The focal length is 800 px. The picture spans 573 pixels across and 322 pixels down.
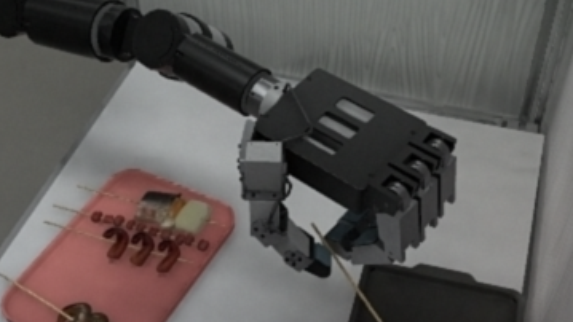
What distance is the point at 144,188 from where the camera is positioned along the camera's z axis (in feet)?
3.896

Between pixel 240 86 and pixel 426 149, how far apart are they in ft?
0.592

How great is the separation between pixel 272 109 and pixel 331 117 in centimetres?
5.7

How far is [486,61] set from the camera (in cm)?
129.5

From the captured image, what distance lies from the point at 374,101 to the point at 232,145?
545mm

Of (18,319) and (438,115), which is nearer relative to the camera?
(18,319)

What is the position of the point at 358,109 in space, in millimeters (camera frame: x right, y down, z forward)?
(64, -47, 736)

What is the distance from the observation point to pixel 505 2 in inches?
47.81

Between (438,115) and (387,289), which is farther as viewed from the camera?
(438,115)

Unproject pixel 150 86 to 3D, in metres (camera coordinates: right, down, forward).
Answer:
(-0.234, -0.128, 1.365)

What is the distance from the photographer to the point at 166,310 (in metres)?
1.017

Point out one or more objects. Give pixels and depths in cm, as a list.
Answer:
- pink tray (138,302): 104.1 cm
- red meat skewer (106,219): 112.5 cm

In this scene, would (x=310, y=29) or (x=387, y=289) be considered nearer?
(x=387, y=289)

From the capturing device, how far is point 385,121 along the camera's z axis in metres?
0.718

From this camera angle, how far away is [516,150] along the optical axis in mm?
1232

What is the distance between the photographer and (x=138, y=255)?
42.16 inches

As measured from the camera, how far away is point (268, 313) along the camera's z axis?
3.380ft

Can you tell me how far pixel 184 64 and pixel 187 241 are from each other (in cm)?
38.3
